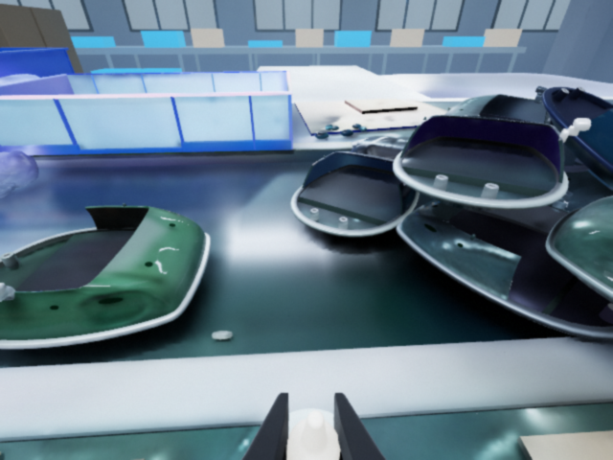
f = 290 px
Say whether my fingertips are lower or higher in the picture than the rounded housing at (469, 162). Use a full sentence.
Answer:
In the picture, the fingertips appear lower than the rounded housing at (469, 162).
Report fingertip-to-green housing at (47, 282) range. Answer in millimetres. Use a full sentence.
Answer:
Measured at the fingertips, my distance to the green housing at (47, 282) is 251 mm.
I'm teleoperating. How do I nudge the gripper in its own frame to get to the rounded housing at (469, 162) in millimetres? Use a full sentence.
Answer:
The end effector reaches the rounded housing at (469, 162) with its fingertips after moving 158 mm to the right, 74 mm up and 210 mm forward.
